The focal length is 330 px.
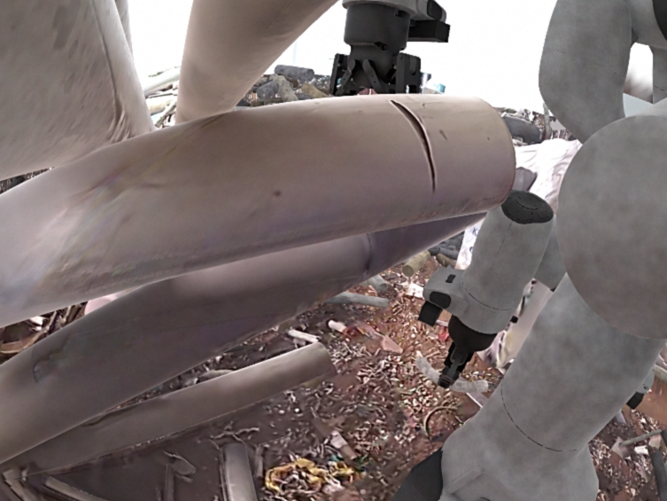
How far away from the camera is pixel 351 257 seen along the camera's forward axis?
38.9 centimetres

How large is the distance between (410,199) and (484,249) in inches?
7.30

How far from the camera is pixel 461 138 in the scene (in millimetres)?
212

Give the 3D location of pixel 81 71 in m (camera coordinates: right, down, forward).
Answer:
(-0.084, -0.062, 0.077)

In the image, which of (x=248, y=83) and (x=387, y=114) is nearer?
(x=248, y=83)

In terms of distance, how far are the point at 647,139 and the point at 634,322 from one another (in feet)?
0.235

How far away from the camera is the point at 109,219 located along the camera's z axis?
6.53 inches

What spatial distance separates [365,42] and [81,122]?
305 mm

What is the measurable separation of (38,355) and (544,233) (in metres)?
0.583

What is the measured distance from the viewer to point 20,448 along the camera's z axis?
0.727ft

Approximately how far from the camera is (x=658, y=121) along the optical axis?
73mm

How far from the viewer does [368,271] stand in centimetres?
41.5

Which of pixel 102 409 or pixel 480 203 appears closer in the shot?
pixel 480 203

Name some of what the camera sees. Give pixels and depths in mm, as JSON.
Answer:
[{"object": "short pipe offcut", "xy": [234, 463], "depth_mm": 409}, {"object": "long beam", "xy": [107, 245], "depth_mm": 170}, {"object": "long pipe", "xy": [98, 434], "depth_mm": 316}]

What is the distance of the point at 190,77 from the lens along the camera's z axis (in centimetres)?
15.2

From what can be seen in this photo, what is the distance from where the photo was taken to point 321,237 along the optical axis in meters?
0.226

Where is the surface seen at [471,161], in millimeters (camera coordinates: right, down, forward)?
(98, -65, 216)

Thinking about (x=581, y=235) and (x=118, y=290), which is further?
(x=118, y=290)
